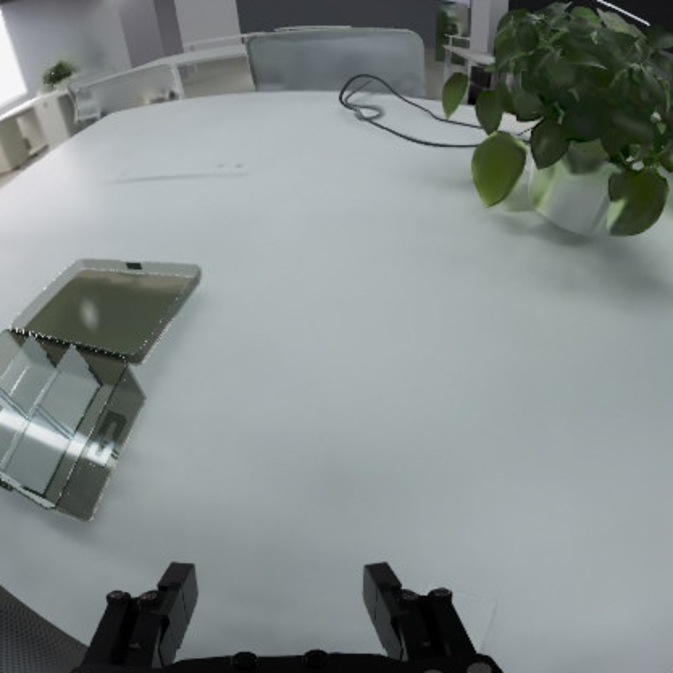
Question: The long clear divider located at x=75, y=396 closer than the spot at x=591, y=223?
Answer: yes

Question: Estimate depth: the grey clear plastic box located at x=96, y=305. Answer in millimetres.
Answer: approx. 276 millimetres

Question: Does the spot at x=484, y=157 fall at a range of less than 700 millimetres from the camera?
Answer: yes

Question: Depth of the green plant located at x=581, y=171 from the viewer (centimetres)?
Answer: approx. 35.7 centimetres

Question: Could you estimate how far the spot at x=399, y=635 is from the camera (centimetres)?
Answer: approx. 7.4 centimetres

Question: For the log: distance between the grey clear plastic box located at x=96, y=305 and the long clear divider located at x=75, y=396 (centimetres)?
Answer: approx. 9.7 centimetres

